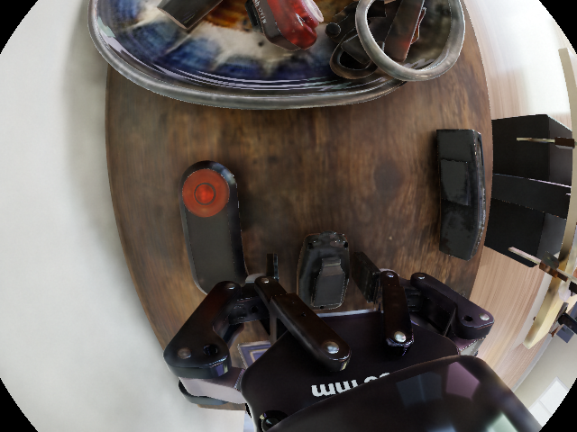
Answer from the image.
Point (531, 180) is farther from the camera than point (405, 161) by 8.2 inches.
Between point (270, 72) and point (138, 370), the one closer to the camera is point (270, 72).
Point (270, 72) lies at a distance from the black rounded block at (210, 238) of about 4.3 inches.
